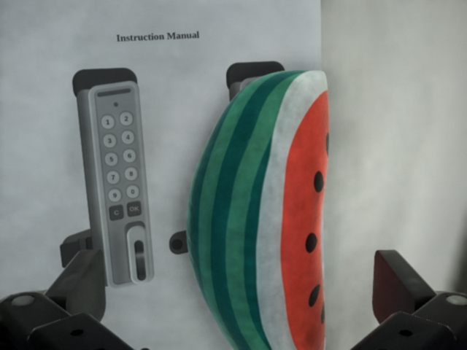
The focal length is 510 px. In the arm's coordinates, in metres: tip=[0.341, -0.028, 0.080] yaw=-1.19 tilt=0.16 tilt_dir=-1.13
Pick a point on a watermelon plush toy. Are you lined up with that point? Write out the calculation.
Watermelon plush toy: pixel (274, 166)
Where the gripper would land: (232, 252)
Offset right in the image: about 0.016 m
Offset up in the image: about 0.032 m
Image right, in the arm's axes = (cos(yaw), sin(yaw)) = (cos(-1.19), sin(-1.19)) = (0.372, -0.928)
Image up, in the arm's axes = (-sin(yaw), cos(yaw)) = (0.928, 0.372)
Move = offset right * image right + offset up * image up = 0.016 * (0.372, -0.928) + 0.032 * (0.928, 0.372) = (0.036, -0.003) m
Target = tip + move = (0.341, -0.028) + (0.036, -0.003) = (0.377, -0.031) m
Distance to move = sqrt(0.036^2 + (-0.003)^2) = 0.036 m
Lined up (within 0.02 m)? 0.036 >= 0.02, so no
